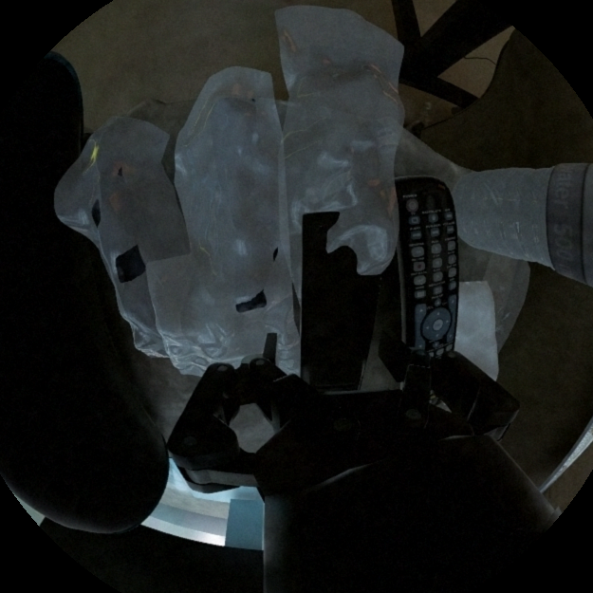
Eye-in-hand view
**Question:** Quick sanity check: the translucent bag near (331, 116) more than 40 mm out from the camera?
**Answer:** Yes

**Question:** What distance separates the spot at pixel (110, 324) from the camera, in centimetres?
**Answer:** 17.0 cm

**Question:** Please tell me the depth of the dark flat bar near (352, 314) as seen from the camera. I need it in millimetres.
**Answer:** 146 mm

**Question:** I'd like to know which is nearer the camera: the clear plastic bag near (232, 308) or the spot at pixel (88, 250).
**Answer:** The clear plastic bag near (232, 308)

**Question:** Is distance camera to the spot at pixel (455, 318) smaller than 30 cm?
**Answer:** Yes

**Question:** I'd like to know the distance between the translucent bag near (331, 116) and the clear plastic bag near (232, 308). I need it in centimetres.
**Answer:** 10.5 cm

